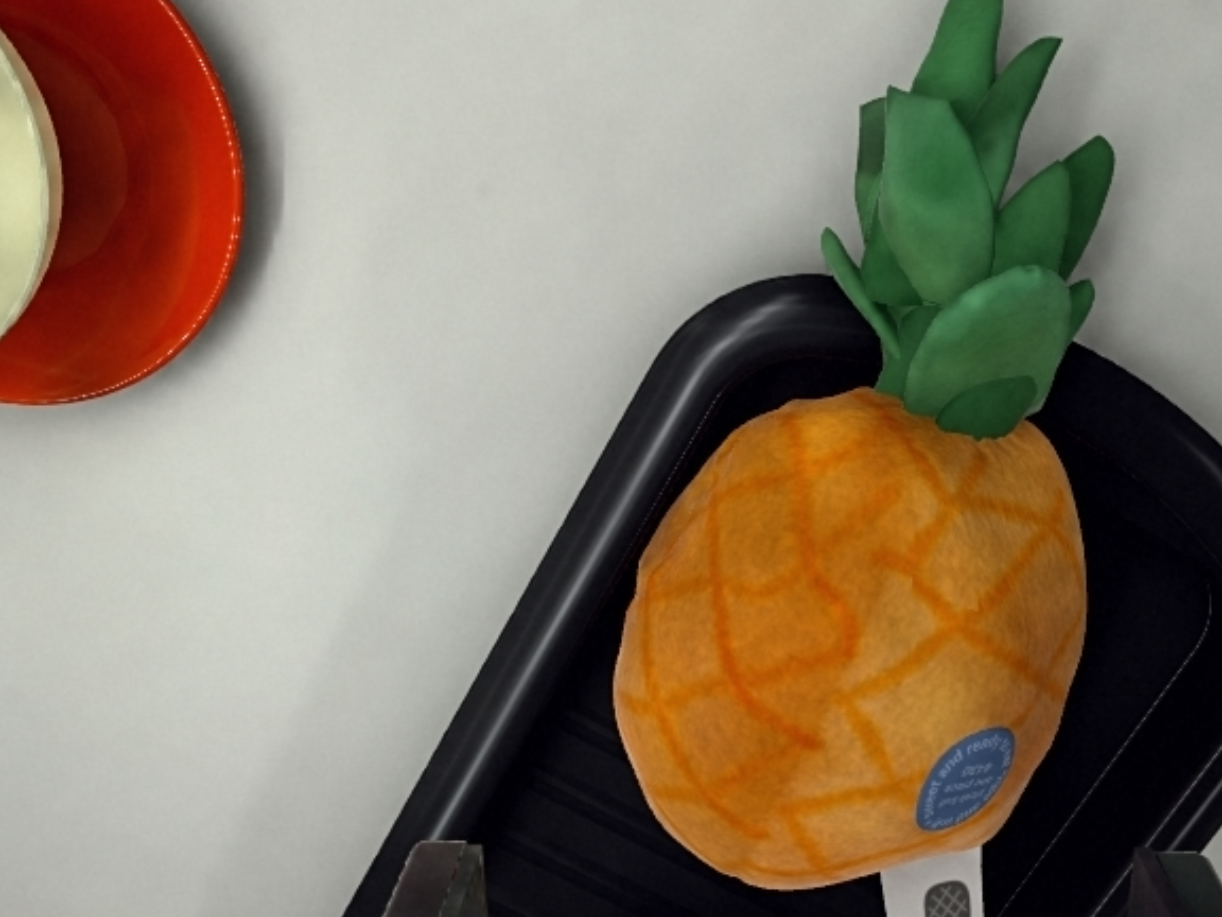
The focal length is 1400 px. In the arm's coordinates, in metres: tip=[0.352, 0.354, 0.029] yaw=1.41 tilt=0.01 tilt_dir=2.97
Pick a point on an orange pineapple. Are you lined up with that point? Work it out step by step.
Orange pineapple: at (877, 652)
Where the gripper would land: (796, 702)
Offset right in the picture ~ 0.013 m
Offset up in the picture ~ 0.009 m
Picture right, in the arm's axes = (cos(yaw), sin(yaw)) = (cos(1.41), sin(1.41)) = (0.160, 0.987)
Picture up, in the arm's axes = (-sin(yaw), cos(yaw)) = (-0.987, 0.160)
Move = offset right * picture right + offset up * picture up = 0.013 * (0.160, 0.987) + 0.009 * (-0.987, 0.160) = (-0.007, 0.014) m
Target = tip + move = (0.352, 0.354) + (-0.007, 0.014) = (0.345, 0.368) m
Length of the move = sqrt((-0.007)**2 + 0.014**2) = 0.016 m
Lined up (within 0.02 m)? 0.016 < 0.02, so yes
